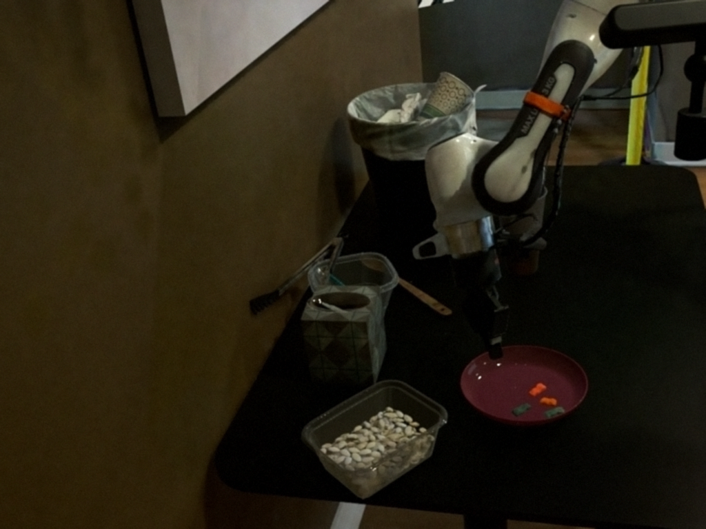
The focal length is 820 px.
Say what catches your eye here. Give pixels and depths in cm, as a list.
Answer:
- pink plastic plate [502, 393]: 125.8 cm
- wooden spoon [442, 310]: 154.1 cm
- paper cup [451, 97]: 168.8 cm
- patterned box [358, 347]: 133.1 cm

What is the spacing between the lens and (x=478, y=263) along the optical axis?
126.6 cm

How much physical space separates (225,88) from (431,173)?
0.349m

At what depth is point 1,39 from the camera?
0.789 m

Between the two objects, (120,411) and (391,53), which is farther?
(391,53)

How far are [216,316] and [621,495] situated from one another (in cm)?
64.0

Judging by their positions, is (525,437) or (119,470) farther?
(525,437)

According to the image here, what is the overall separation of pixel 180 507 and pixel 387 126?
87.3cm

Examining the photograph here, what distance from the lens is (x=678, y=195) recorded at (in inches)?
73.62

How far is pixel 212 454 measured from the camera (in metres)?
1.272

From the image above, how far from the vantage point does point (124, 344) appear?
1017mm

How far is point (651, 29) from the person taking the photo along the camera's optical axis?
2.336ft

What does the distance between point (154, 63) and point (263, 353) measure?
60.8 centimetres

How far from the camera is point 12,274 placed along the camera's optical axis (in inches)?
32.01

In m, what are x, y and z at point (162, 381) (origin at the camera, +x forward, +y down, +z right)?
(1.113, 0.160, -0.259)

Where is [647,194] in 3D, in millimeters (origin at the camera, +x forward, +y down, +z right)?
(1890, -161, 679)

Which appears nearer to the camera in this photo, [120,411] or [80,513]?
[80,513]

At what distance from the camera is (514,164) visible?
113.9 cm
